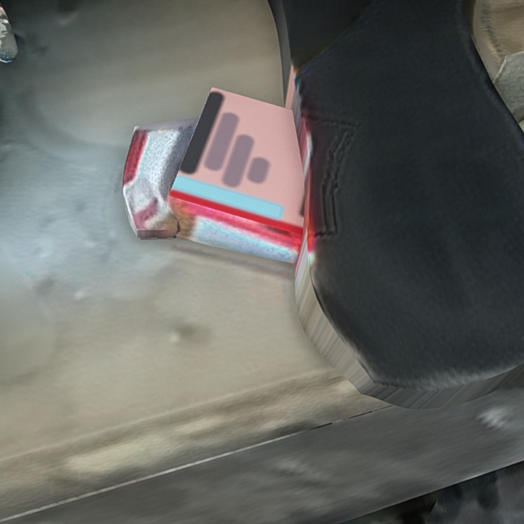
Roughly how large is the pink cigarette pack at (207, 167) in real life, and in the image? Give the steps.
Physical span ≈ 4.9 cm
Endpoints: (126, 154), (303, 183)
Apparent span = √((303 − 126)² + (183 − 154)²) = 179 px
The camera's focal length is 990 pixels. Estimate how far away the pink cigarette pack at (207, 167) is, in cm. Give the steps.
Depth = focal length × physical span / apparent span = 990 × 4.9 / 179 = 27.1 cm
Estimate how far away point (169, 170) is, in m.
0.263
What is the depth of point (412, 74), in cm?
28.7
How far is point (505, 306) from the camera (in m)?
0.230
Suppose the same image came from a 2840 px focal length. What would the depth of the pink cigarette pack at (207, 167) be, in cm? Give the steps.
Depth = focal length × physical span / apparent span = 2840 × 4.9 / 179 = 77.7 cm
